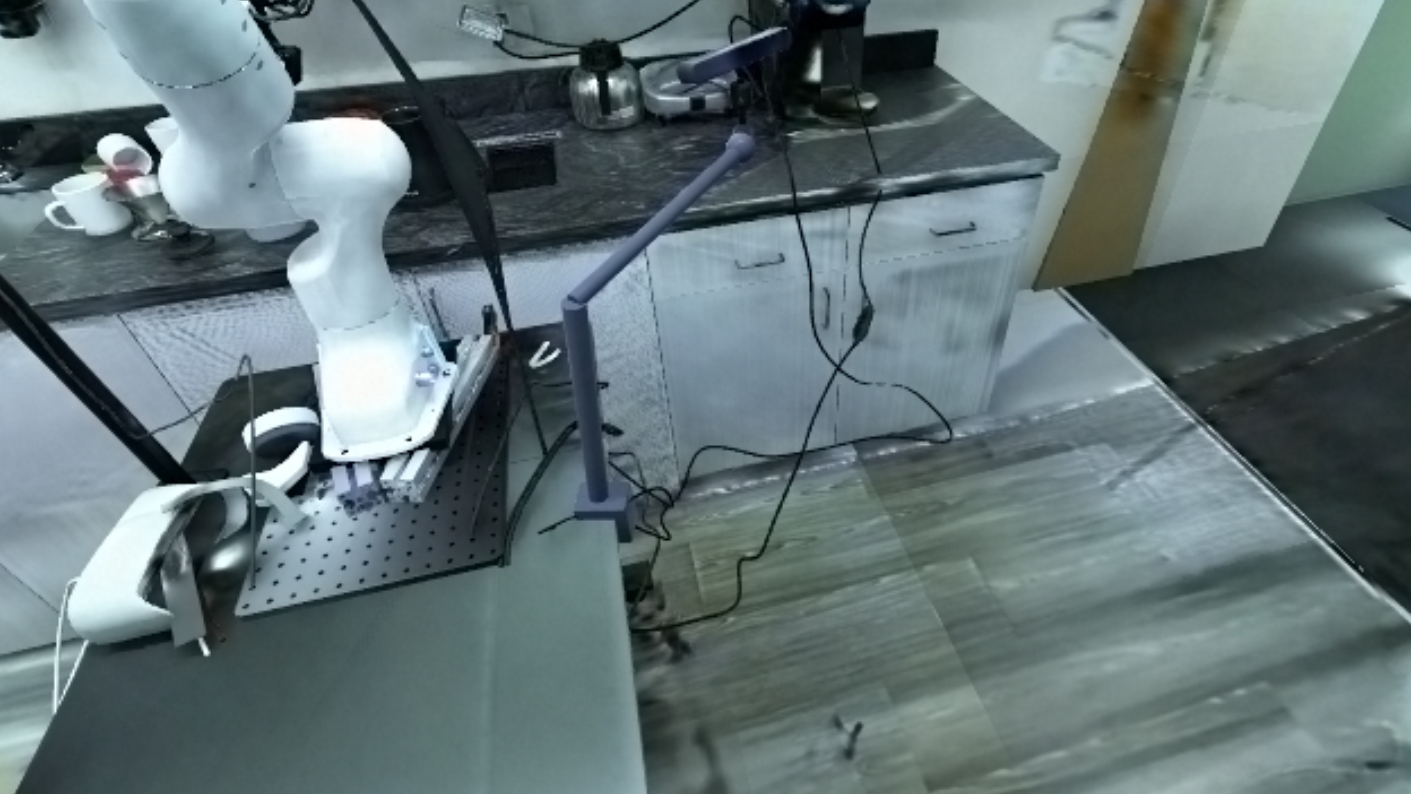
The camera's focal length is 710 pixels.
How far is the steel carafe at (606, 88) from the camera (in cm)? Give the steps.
Actual size: about 16.7 cm
Edges: (604, 52), (609, 131)
Apparent size = sqrt((609 - 604)^2 + (131 - 52)^2) = 79 px
Distance = focal length * actual size / apparent size = 710 * 16.7 / 79 = 150.1 cm
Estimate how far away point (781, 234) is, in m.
1.444
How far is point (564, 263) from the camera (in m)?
1.358
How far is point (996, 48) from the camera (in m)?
1.999
